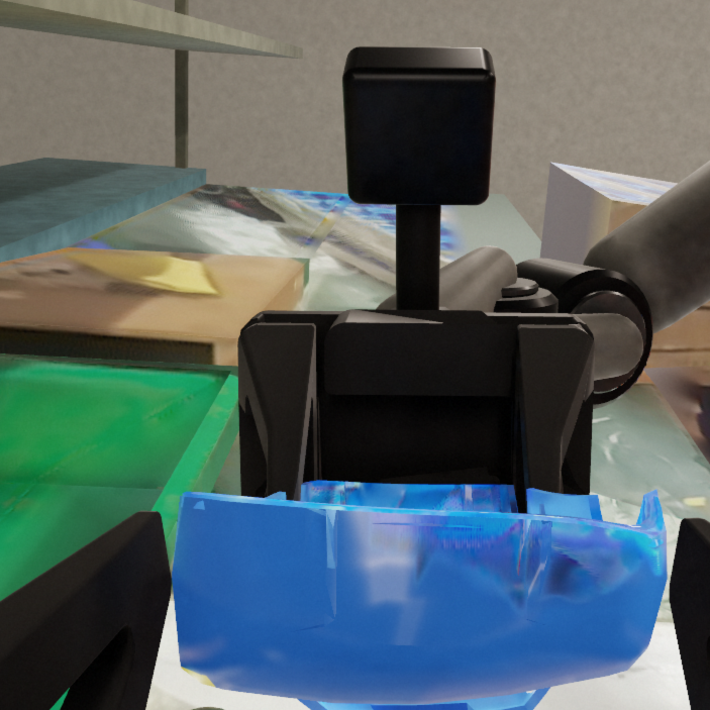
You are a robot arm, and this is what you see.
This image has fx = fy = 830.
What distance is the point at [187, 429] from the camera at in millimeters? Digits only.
614

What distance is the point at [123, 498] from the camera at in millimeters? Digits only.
602

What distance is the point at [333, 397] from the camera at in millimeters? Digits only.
253

